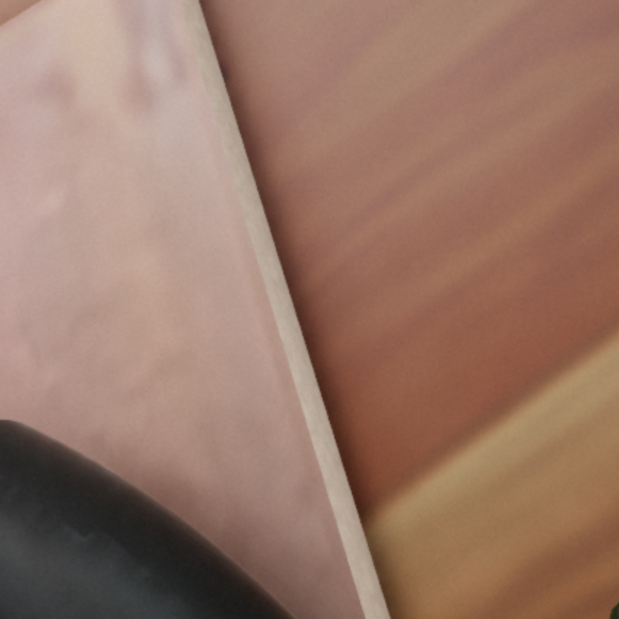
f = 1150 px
Query: how far in front of the tool tip is the surface at (163, 224), along the approach
(in centimetres) Reply in plain English.
Result: 13.6 cm forward.
